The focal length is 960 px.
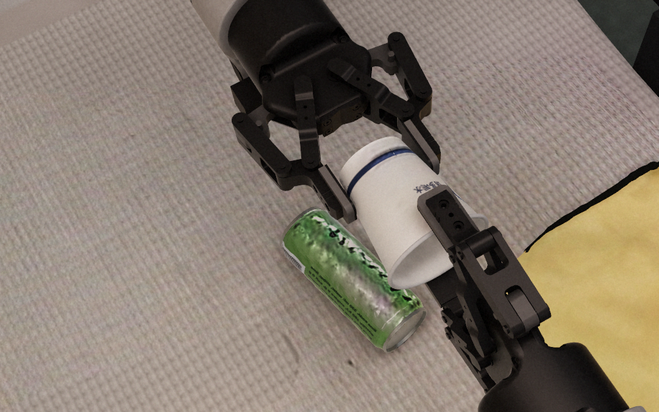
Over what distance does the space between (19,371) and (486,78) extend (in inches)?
21.12

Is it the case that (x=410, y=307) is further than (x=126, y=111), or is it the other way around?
(x=126, y=111)

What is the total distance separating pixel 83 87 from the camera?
1.016 m

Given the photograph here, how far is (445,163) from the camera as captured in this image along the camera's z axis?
94.7cm

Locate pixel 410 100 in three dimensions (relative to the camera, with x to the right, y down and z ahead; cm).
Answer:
(5.5, -7.2, 65.8)

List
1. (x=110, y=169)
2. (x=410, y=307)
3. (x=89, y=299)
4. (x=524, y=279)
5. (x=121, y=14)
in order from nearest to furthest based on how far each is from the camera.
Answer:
(x=524, y=279)
(x=410, y=307)
(x=89, y=299)
(x=110, y=169)
(x=121, y=14)

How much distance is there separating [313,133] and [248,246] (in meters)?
0.300

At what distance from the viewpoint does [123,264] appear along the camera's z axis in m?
0.922

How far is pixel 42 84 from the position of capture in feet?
3.353

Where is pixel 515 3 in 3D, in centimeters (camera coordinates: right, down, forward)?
(19.8, -21.6, 102.6)

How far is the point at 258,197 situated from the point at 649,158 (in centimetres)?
38.2

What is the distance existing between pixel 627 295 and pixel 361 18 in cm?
40.0

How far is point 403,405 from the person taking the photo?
84.3cm

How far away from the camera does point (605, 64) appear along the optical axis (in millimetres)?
985

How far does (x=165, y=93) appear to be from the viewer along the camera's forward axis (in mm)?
1006

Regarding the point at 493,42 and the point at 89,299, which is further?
the point at 493,42

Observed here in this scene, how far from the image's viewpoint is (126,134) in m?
0.987
